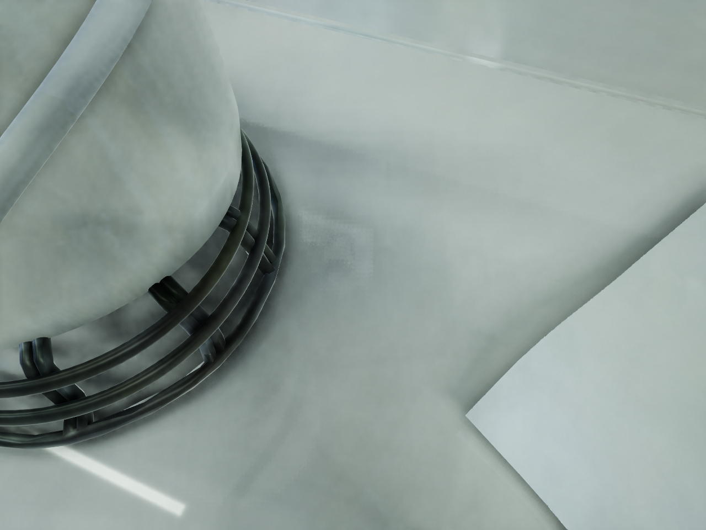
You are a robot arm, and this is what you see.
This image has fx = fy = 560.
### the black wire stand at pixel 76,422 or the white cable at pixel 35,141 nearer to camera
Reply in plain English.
The black wire stand at pixel 76,422 and the white cable at pixel 35,141 differ in depth, and the closer of them is the white cable.

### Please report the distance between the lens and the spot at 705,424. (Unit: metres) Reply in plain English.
The spot at 705,424 appears at a camera distance of 0.180 m.

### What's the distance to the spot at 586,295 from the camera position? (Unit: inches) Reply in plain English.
The spot at 586,295 appears at a camera distance of 8.8 in.

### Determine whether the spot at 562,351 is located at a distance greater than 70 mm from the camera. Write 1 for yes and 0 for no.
1

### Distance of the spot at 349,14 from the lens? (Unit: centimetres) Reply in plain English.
The z-distance from the camera to the spot at 349,14 is 30.8 cm.

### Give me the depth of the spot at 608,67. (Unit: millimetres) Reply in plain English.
The depth of the spot at 608,67 is 275 mm.

